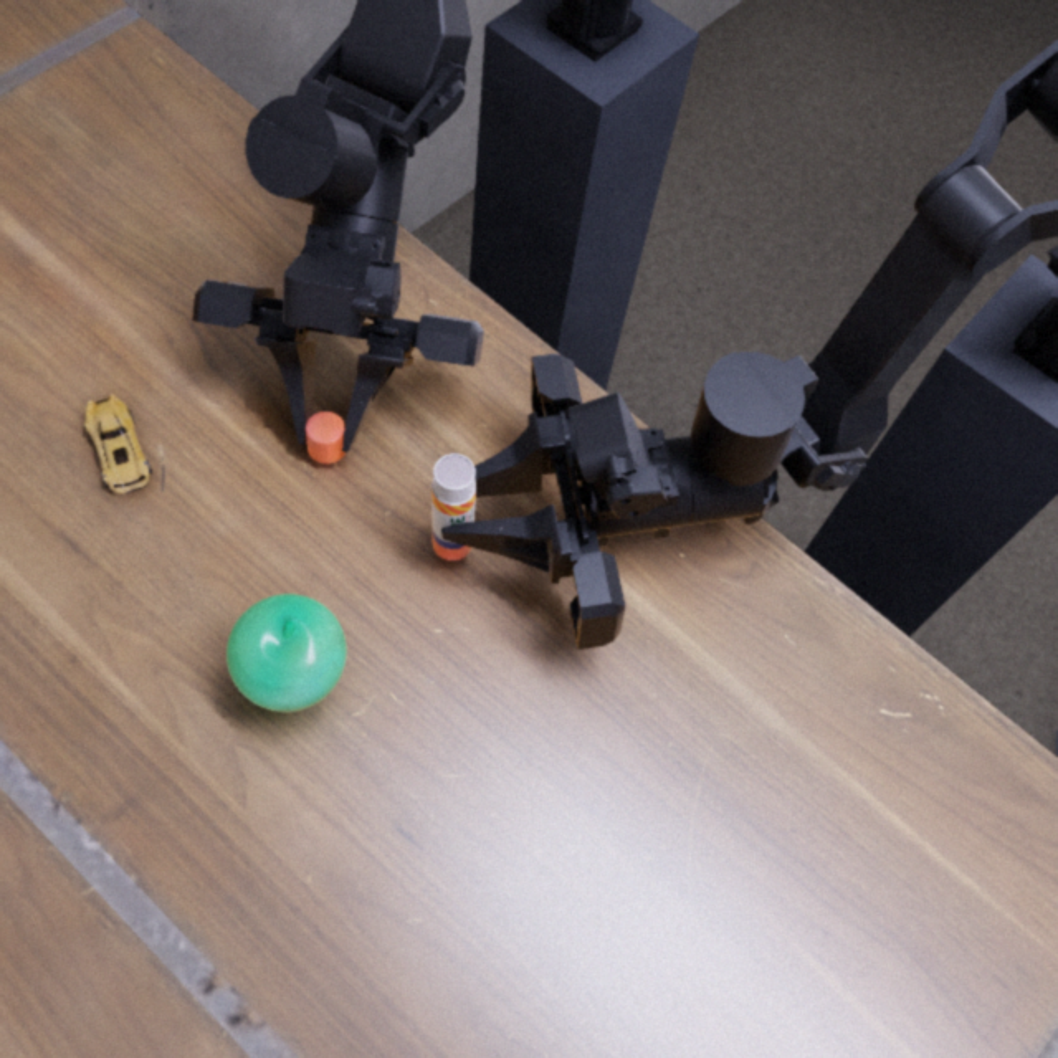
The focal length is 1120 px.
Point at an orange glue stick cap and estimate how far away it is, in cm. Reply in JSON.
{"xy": [319, 432], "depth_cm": 76.4}
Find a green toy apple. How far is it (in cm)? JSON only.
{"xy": [285, 645], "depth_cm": 65.3}
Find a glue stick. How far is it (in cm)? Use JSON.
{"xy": [458, 468], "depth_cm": 66.8}
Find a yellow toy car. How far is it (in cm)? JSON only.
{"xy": [113, 432], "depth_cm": 77.0}
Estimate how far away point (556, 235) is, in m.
1.15
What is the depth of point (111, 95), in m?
0.93
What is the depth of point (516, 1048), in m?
0.63
